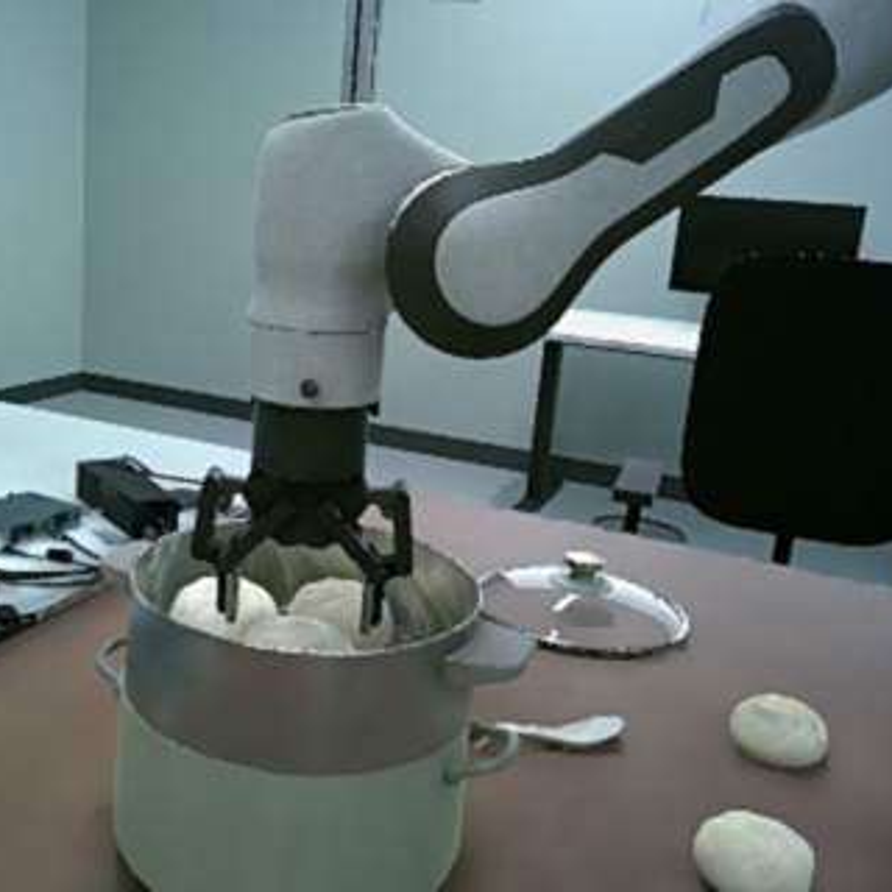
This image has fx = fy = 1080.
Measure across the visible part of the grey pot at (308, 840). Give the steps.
Real span ≈ 23.2 cm
Edges: (117, 758), (459, 839)
Span in the image = √((459 - 117)² + (839 - 758)²) = 351 px
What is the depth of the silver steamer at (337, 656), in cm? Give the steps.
Real span ≈ 25.1 cm
Edges: (125, 646), (526, 666)
Span in the image = √((526 - 125)² + (666 - 646)²) = 401 px
Depth = focal length × real span / span in the image = 1080 × 25.1 / 401 = 67.6 cm
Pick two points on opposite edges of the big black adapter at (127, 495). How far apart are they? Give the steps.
Real span ≈ 8.3 cm
Edges: (108, 521), (144, 474)
Span in the image = √((144 - 108)² + (521 - 474)²) = 59 px
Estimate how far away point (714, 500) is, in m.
2.208
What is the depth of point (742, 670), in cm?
112.5
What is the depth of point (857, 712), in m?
1.050
